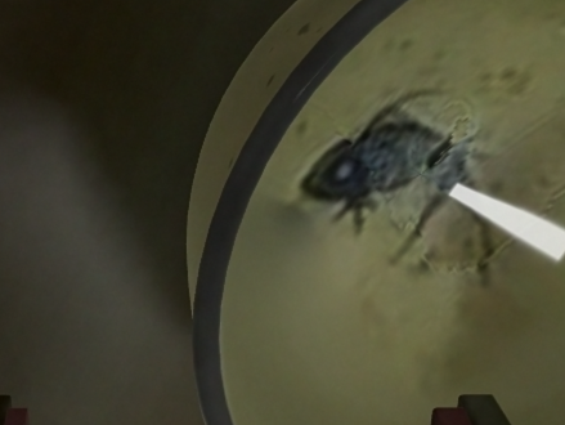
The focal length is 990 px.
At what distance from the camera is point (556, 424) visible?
19.6 cm

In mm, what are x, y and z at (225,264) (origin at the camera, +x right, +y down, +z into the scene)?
(-7, 7, 129)

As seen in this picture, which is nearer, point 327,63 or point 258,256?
point 327,63

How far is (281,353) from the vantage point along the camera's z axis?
18.2 centimetres

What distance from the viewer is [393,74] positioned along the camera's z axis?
0.176 metres

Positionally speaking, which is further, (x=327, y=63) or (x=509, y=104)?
(x=509, y=104)

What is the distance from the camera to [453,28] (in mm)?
174

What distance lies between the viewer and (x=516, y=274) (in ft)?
0.660

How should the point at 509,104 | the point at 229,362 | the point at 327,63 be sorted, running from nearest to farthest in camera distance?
1. the point at 327,63
2. the point at 229,362
3. the point at 509,104

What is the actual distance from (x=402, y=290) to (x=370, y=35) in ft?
0.177

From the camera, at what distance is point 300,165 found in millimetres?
176

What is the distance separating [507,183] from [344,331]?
0.043 metres

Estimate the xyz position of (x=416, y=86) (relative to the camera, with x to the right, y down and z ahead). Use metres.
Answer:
(0.024, -0.023, 0.181)

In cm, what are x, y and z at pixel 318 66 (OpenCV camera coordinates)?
(0.4, -1.8, 12.2)

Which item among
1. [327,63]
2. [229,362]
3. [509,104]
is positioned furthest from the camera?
[509,104]

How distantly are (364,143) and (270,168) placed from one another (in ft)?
0.070

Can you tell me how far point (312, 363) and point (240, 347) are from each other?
2.0 cm

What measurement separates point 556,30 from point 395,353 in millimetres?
67

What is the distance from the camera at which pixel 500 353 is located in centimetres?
20.2

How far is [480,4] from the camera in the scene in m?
0.172

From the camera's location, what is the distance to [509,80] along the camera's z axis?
18.5 cm
